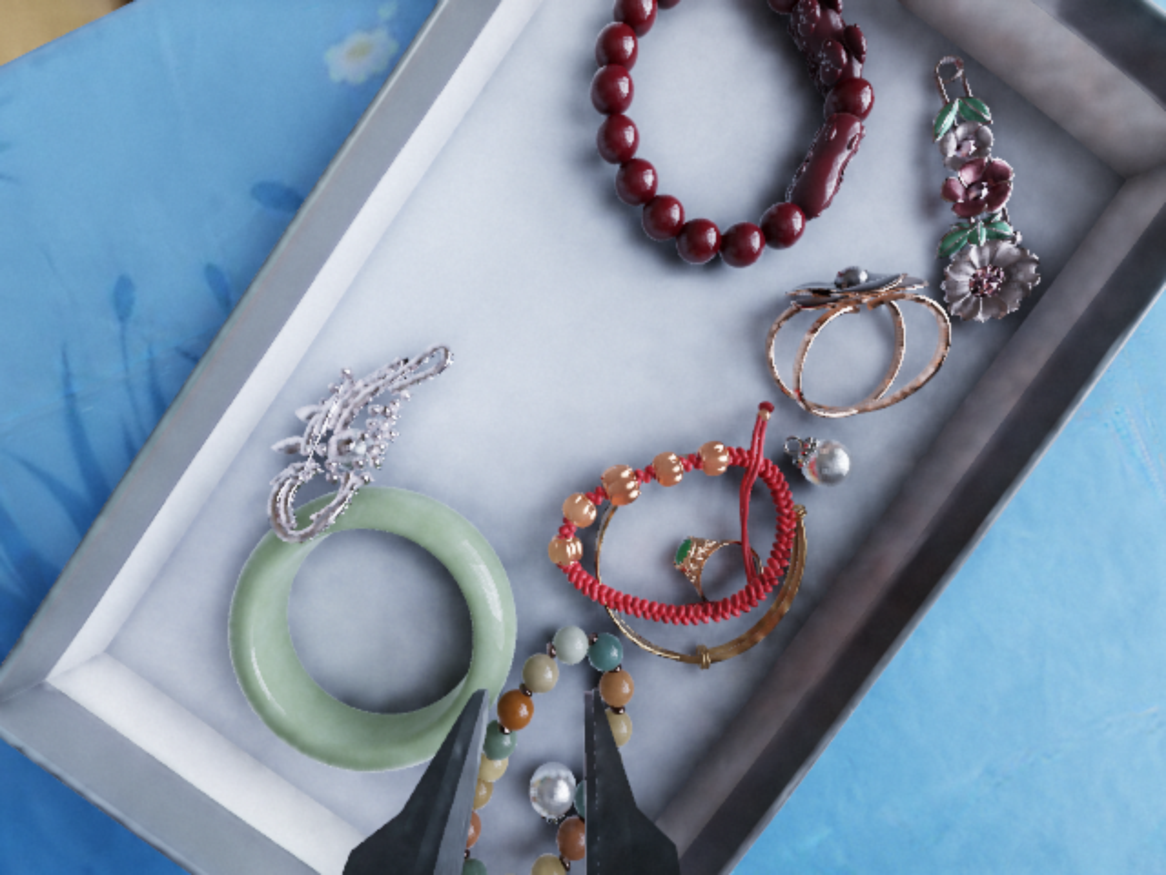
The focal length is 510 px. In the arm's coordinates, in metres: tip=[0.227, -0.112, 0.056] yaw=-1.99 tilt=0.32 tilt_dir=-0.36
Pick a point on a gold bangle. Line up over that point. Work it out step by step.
Gold bangle: at (707, 655)
Where the gripper would land: (554, 607)
Error right in the picture ≈ 0.046 m
Error up in the picture ≈ -0.011 m
Picture right, in the arm's axes = (cos(yaw), sin(yaw)) = (cos(-1.99), sin(-1.99)) = (-0.407, -0.913)
Picture up, in the arm's axes = (-sin(yaw), cos(yaw)) = (0.913, -0.407)
Move = error right × picture right + error up × picture up = 0.046 × (-0.407, -0.913) + (-0.011) × (0.913, -0.407) = (-0.029, -0.038) m
Target = tip + move = (0.227, -0.112) + (-0.029, -0.038) = (0.198, -0.150) m
Length of the move = √((-0.029)² + (-0.038)²) = 0.048 m
Lined up before the move (within 0.02 m)? 0.048 ≥ 0.02, so no
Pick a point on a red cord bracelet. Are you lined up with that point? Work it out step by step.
Red cord bracelet: at (622, 487)
Where the gripper would land: (554, 607)
Error right in the picture ≈ 0.020 m
Error up in the picture ≈ 0.039 m
Picture right, in the arm's axes = (cos(yaw), sin(yaw)) = (cos(-1.99), sin(-1.99)) = (-0.407, -0.913)
Picture up, in the arm's axes = (-sin(yaw), cos(yaw)) = (0.913, -0.407)
Move = error right × picture right + error up × picture up = 0.020 × (-0.407, -0.913) + 0.039 × (0.913, -0.407) = (0.027, -0.034) m
Target = tip + move = (0.227, -0.112) + (0.027, -0.034) = (0.254, -0.146) m
Length of the move = √(0.027² + (-0.034)²) = 0.043 m
Lined up (within 0.02 m)? 0.043 ≥ 0.02, so no
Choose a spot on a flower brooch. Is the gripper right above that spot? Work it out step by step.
Flower brooch: at (986, 185)
Where the gripper would land: (554, 607)
Error right in the picture ≈ 0.120 m
Error up in the picture ≈ 0.121 m
Picture right, in the arm's axes = (cos(yaw), sin(yaw)) = (cos(-1.99), sin(-1.99)) = (-0.407, -0.913)
Picture up, in the arm's axes = (-sin(yaw), cos(yaw)) = (0.913, -0.407)
Move = error right × picture right + error up × picture up = 0.120 × (-0.407, -0.913) + 0.121 × (0.913, -0.407) = (0.062, -0.159) m
Target = tip + move = (0.227, -0.112) + (0.062, -0.159) = (0.289, -0.271) m
Length of the move = √(0.062² + (-0.159)²) = 0.171 m
Lined up (within 0.02 m)? 0.171 ≥ 0.02, so no
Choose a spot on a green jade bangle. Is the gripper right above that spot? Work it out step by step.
Green jade bangle: at (439, 531)
Where the gripper would land: (554, 607)
Error right in the picture ≈ -0.030 m
Error up in the picture ≈ 0.027 m
Picture right, in the arm's axes = (cos(yaw), sin(yaw)) = (cos(-1.99), sin(-1.99)) = (-0.407, -0.913)
Picture up, in the arm's axes = (-sin(yaw), cos(yaw)) = (0.913, -0.407)
Move = error right × picture right + error up × picture up = -0.030 × (-0.407, -0.913) + 0.027 × (0.913, -0.407) = (0.037, 0.016) m
Target = tip + move = (0.227, -0.112) + (0.037, 0.016) = (0.264, -0.096) m
Length of the move = √(0.037² + 0.016²) = 0.040 m
Lined up (within 0.02 m)? 0.040 ≥ 0.02, so no
